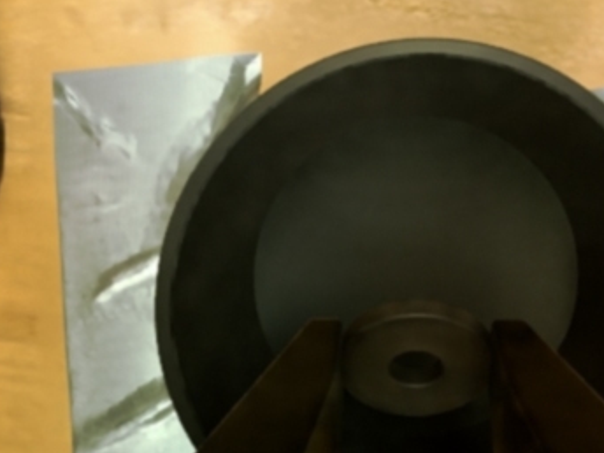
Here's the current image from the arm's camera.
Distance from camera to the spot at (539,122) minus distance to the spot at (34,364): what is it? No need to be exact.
-2 inches

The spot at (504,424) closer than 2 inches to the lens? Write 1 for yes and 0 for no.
0

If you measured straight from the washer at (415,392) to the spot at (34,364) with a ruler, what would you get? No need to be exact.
5 inches

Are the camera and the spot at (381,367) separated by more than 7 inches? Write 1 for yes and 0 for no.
0

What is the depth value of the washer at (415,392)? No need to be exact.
4 inches

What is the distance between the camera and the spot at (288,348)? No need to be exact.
4 inches

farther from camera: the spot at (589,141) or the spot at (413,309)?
The spot at (589,141)

